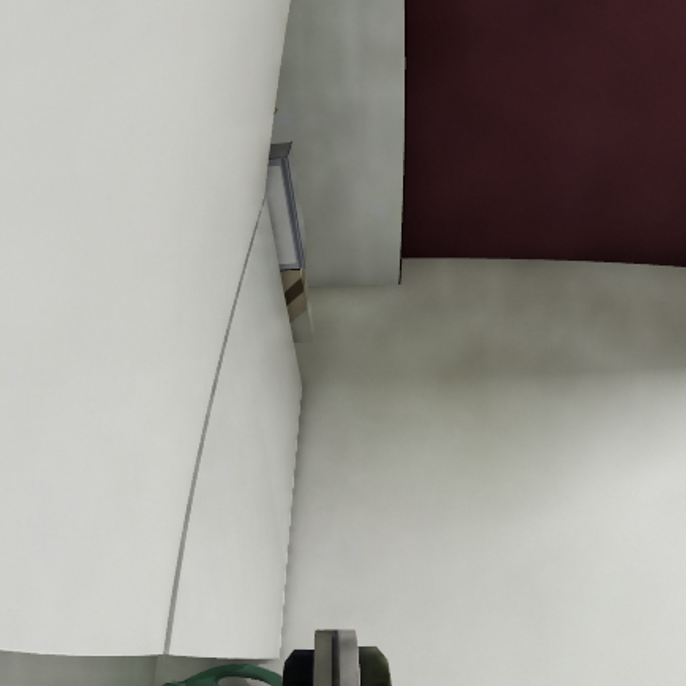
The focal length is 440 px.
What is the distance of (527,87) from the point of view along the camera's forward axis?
1.078 meters

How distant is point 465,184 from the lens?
1352 mm

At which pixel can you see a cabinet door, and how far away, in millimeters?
[207, 587], 434 millimeters

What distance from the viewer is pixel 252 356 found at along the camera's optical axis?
2.258ft

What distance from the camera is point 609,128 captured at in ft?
3.737

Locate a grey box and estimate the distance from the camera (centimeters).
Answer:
[296,253], 89.8 centimeters

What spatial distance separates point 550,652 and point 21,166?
112.5cm

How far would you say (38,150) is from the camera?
0.091 meters

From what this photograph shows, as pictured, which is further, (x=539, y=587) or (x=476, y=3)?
(x=476, y=3)

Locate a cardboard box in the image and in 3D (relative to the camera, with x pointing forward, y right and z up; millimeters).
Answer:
[302,335], at (1095, -100, 18)

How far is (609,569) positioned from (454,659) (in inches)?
17.14

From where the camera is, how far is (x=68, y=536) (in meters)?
0.138

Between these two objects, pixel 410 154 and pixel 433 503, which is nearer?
pixel 433 503

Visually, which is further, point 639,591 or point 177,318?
point 639,591

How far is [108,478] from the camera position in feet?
0.601

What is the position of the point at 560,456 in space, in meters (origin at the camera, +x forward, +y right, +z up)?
(1.061, 0.582, -0.301)

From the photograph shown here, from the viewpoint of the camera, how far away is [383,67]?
0.949 meters

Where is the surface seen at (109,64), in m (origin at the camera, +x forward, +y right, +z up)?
(0.114, -0.078, 0.094)

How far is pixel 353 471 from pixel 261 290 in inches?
21.64

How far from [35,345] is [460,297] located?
4.730 feet
